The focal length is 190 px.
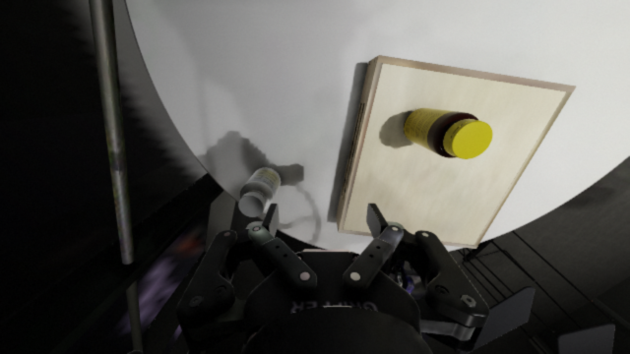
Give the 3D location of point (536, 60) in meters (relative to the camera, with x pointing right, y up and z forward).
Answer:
(0.353, 0.186, 0.301)

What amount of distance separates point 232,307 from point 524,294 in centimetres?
147.8

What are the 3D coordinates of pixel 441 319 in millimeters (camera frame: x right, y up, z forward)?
(59, -67, 89)

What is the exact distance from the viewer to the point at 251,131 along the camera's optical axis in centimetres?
35.4

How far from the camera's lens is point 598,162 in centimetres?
36.5

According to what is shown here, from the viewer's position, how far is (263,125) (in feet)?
1.145

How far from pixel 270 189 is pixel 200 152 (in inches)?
6.79

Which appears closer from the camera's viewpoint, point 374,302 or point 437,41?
point 374,302

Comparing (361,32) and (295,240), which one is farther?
(295,240)

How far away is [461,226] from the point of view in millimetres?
365

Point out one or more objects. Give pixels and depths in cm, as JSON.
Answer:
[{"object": "white cylinder", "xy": [253, 200], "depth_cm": 29.3}, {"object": "white bottle", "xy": [270, 180], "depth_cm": 33.9}, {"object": "yellow bottle", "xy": [430, 135], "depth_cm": 21.9}]

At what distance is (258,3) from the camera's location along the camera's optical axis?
0.279 m

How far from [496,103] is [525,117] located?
53mm

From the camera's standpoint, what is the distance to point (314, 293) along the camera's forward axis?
0.307 ft

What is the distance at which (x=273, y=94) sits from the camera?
32.8cm

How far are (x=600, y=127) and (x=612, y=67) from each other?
101 mm

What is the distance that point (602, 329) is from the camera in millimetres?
1032
